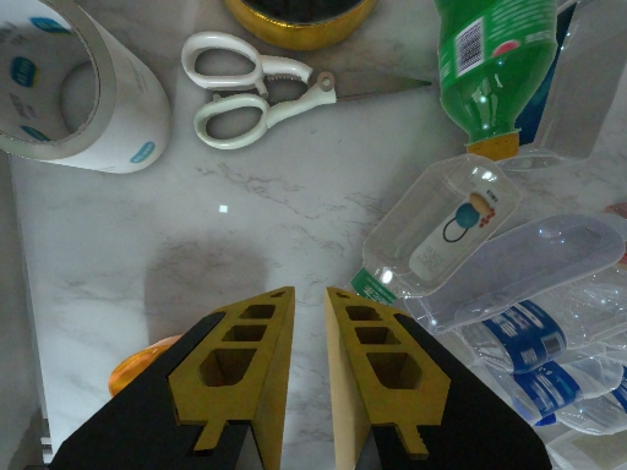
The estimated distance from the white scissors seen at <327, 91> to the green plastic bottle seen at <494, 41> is 4 in.
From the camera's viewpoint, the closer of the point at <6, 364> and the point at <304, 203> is the point at <304, 203>.
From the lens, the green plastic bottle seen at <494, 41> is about 4 in away.
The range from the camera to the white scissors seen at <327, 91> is 6 in.
